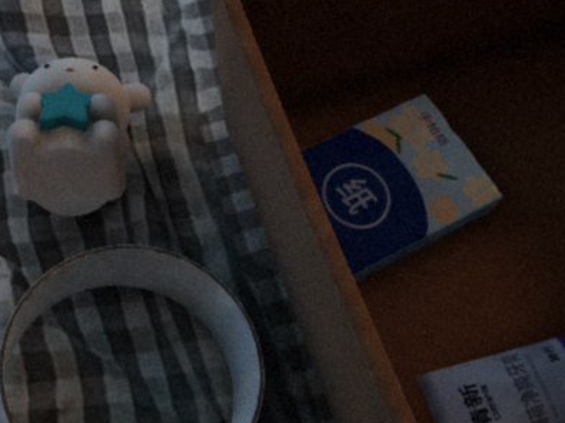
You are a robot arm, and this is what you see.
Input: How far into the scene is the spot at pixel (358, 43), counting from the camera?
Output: It's about 0.284 m away.
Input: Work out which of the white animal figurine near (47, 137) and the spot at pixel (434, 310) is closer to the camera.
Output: It's the white animal figurine near (47, 137).
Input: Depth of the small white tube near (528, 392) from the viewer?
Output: Estimated at 0.257 m.
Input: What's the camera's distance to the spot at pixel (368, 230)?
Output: Approximately 0.267 m.
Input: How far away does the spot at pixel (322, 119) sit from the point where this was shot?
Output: I'd say 0.307 m.
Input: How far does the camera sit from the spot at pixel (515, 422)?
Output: The depth is 0.255 m.
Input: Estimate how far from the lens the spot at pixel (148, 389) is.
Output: Looks like 0.254 m.
